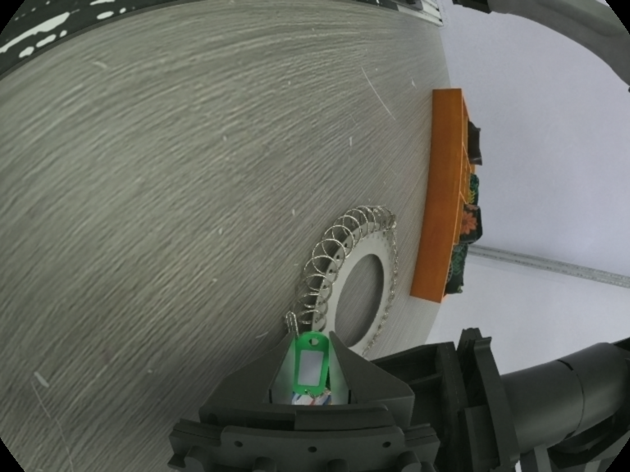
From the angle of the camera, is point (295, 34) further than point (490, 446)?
Yes

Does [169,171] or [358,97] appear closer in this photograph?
[169,171]

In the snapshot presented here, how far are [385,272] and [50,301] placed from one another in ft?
0.84

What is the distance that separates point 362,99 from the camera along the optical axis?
19.3 cm

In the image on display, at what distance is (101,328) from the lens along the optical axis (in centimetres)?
7.4

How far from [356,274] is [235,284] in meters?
0.12

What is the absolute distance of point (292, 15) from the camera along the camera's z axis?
120mm

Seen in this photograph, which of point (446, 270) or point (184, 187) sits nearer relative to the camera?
point (184, 187)

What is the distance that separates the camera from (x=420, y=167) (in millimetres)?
329

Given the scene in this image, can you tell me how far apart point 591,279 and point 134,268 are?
1.11 metres

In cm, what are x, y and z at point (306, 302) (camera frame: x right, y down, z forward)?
(-0.6, 4.6, 17.5)

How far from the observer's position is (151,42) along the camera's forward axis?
0.227ft

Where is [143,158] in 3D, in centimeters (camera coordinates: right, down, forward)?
(-6.7, -3.0, 8.2)

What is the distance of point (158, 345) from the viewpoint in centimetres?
9.5

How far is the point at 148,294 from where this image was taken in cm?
9.1

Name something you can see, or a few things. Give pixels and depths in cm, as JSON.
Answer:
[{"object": "orange wooden compartment box", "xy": [447, 139], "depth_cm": 34.0}]

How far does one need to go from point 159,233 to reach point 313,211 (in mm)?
98

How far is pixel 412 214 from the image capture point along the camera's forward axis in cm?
32.3
